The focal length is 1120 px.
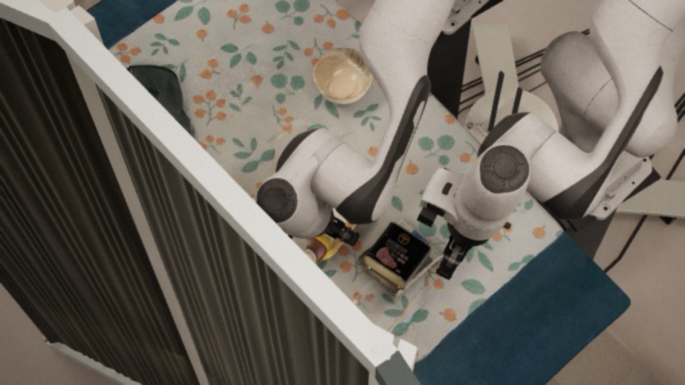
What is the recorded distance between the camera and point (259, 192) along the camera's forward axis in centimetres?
174.0

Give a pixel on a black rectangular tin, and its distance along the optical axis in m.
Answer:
(396, 243), 2.032 m

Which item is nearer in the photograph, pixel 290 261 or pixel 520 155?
pixel 290 261

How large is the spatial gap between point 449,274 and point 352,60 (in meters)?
0.63

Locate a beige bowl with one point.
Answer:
(346, 68)

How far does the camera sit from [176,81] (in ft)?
7.42

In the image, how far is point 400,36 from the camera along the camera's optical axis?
1.67 metres

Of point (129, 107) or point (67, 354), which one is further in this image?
point (67, 354)

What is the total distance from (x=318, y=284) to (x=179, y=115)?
1.32m

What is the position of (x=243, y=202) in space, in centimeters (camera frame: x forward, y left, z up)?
(99.6, 8.7, -0.9)

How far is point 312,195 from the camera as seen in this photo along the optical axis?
1.78 metres

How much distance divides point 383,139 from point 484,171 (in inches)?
8.51

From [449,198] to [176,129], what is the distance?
0.73 meters

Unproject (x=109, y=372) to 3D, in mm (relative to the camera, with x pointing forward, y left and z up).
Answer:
(2701, 561, -435)

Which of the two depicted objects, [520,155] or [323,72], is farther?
[323,72]

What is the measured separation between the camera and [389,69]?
5.530 feet

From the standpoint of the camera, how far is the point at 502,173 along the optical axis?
155.8cm

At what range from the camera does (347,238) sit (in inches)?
76.45

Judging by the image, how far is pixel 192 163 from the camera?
101.4cm
